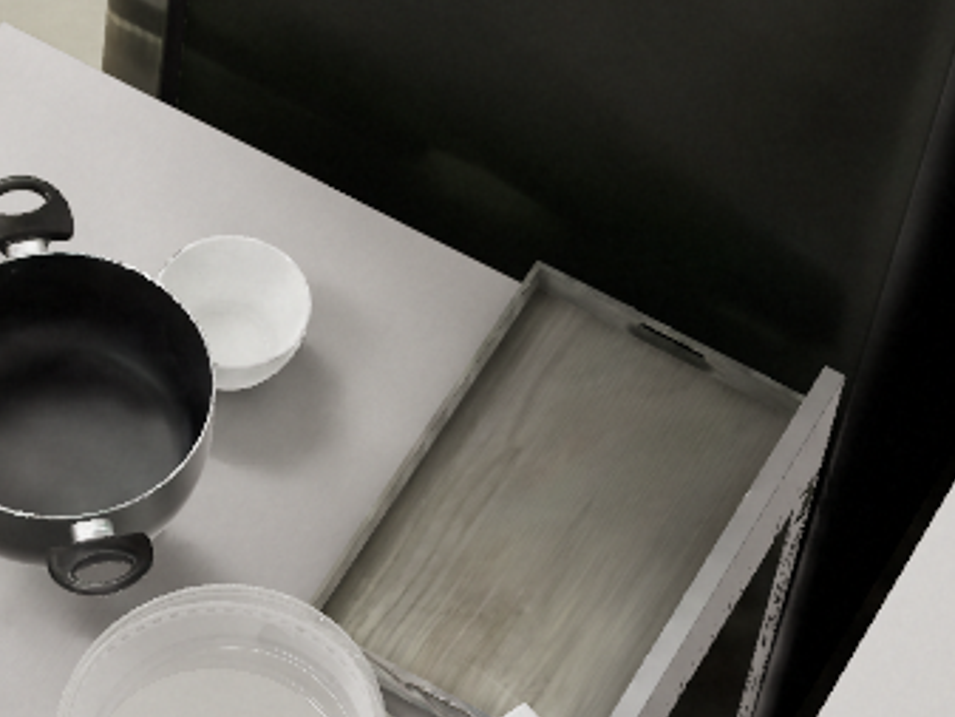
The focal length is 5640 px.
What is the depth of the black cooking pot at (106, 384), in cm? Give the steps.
Actual size ≈ 26.0 cm
Opposite edges: (23, 563), (111, 258)
Size in the image = sqrt((111 - 23)^2 + (563 - 258)^2) = 317 px
Depth = focal length * actual size / size in the image = 5640 * 26.0 / 317 = 462.6 cm
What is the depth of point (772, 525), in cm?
463.5
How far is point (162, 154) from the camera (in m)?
4.805
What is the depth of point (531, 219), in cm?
481.8
